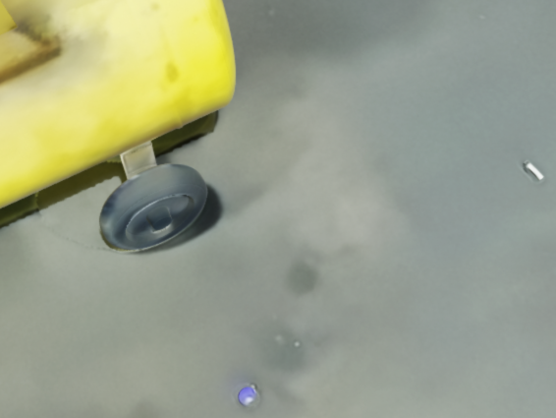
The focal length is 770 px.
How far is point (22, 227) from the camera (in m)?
0.850
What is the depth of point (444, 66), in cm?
79.7
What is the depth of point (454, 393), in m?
0.697
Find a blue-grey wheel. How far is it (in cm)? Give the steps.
Position in the image: (154, 194)
Endpoints: (102, 231), (204, 180)
Span in pixels = √((204 − 102)² + (231 − 180)²) = 114 px
True span ≈ 11.0 cm
Distance = focal length × true span / span in pixels = 770 × 11.0 / 114 = 74.3 cm
